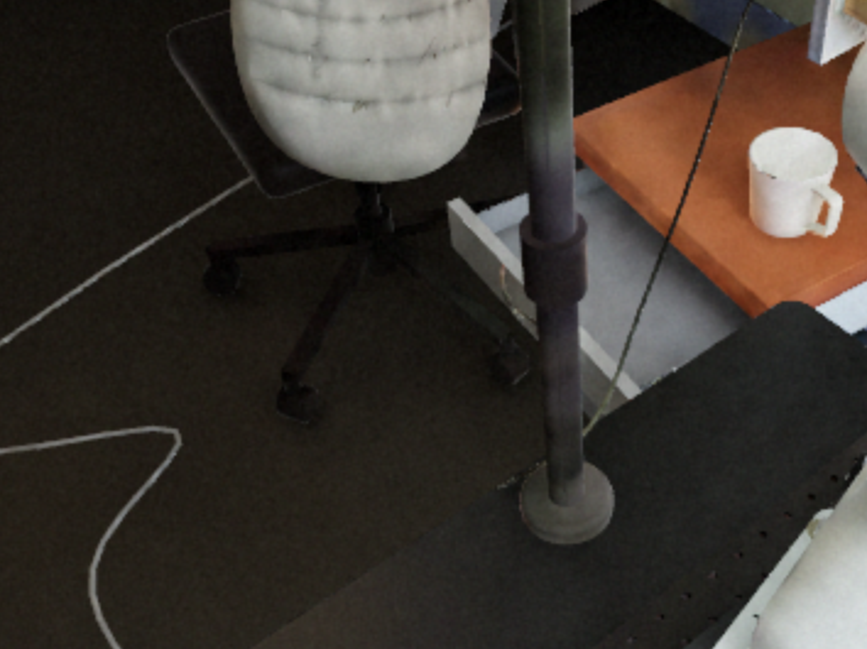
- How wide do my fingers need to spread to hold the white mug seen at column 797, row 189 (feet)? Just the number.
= 0.3
